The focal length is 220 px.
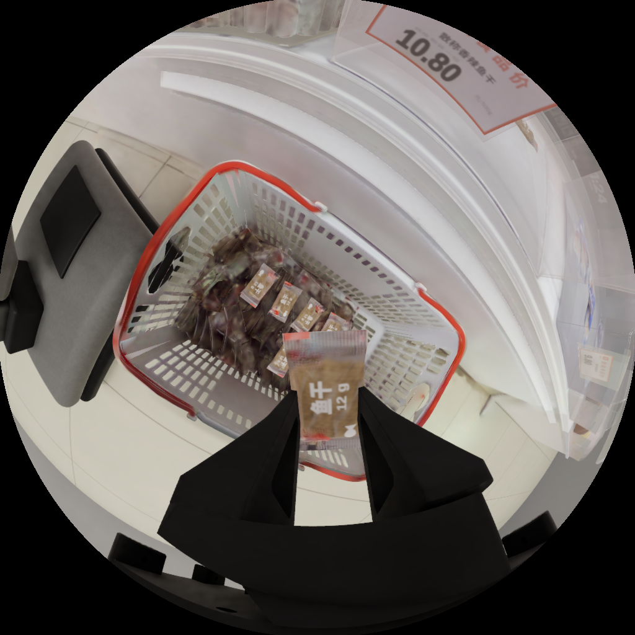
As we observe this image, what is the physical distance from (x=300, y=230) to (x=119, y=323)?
297 mm

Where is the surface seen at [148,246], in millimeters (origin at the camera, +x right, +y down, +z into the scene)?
(-213, -90, 212)

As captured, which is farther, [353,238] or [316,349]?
[353,238]

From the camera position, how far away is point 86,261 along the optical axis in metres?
0.215

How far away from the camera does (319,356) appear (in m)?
0.098

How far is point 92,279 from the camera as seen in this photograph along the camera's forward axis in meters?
0.223

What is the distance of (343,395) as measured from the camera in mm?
99

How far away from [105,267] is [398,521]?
0.421m

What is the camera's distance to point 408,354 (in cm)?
43.0

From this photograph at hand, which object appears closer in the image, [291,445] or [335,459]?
[291,445]

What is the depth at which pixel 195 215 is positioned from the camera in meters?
0.244

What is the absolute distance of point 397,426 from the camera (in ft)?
0.198

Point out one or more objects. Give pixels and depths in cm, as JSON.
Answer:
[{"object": "brown snack", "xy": [322, 364], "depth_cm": 9.7}]

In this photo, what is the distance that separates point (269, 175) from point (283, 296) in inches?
9.10

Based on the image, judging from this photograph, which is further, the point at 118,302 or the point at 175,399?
the point at 118,302

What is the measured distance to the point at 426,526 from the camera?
2.4 cm

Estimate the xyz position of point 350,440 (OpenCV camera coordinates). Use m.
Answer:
(0.019, 0.070, 0.112)

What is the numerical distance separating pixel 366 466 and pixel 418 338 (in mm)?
395
